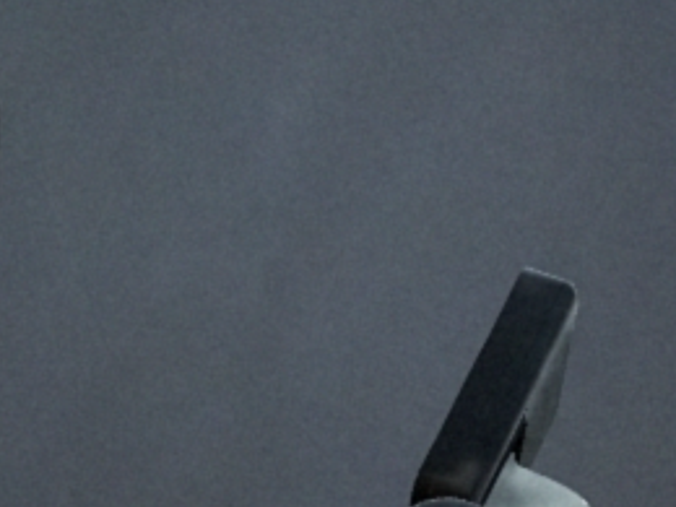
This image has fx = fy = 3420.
<question>How far off is the spot at 354,435 from whoever took this picture (cm)? Round it. Answer in a sentence.</question>
<answer>It's about 59 cm away.</answer>
<question>Tell me the distance between the spot at 40,185 and the spot at 102,180. In cm, please. Round it. Tell me briefly.</question>
<answer>~1 cm</answer>
<question>What depth would a depth sensor at the camera report for the spot at 11,113 (cm)? Round it. Tell me briefly.</question>
<answer>Approximately 63 cm.</answer>
<question>What's the distance from my viewpoint to the spot at 614,157 (cm)? Round it. Answer in a sentence.</question>
<answer>It's roughly 61 cm from the lens.</answer>
<question>Give me the range from the camera to the spot at 40,185. In cm, please. Round it. Tell me briefly.</question>
<answer>Approximately 62 cm.</answer>
<question>Length of the straight line joining the spot at 305,370 and the spot at 11,113 (cm)? Round it. Tell me briefly.</question>
<answer>About 8 cm.</answer>
